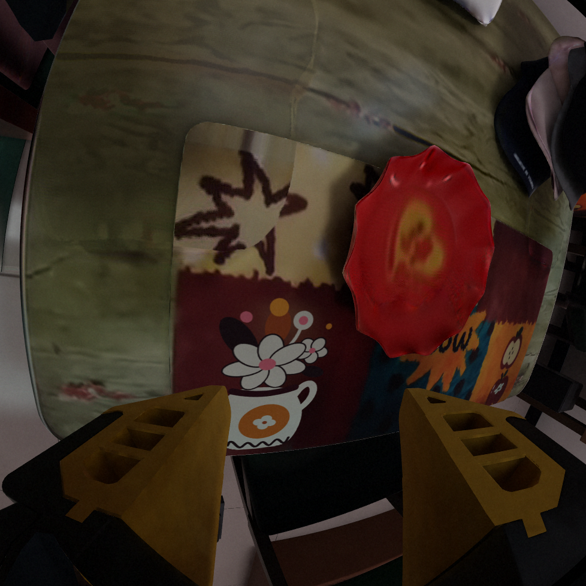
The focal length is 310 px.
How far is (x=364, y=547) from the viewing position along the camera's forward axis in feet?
3.617

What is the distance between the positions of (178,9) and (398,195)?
0.834 feet

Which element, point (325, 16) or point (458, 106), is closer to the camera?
point (325, 16)

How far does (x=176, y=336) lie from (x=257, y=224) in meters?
0.109

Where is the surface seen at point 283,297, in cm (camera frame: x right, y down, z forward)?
(-0.8, 0.4, 26.0)

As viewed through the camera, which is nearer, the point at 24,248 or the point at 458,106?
the point at 24,248

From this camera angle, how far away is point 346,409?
0.323 meters

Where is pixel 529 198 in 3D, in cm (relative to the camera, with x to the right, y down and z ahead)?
(35.6, -14.3, 36.5)

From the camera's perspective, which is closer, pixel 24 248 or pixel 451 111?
pixel 24 248

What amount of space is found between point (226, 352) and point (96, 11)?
1.016 ft

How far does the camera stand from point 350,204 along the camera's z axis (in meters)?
0.260

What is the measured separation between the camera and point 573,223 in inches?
31.67

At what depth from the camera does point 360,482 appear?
471 millimetres

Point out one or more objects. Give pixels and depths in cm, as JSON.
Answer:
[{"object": "red scalloped dish", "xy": [441, 266], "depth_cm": 31.5}]

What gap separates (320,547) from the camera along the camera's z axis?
1.093 m

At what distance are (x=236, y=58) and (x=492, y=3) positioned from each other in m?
0.356

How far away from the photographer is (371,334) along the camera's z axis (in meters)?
0.261

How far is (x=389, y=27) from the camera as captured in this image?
225 millimetres
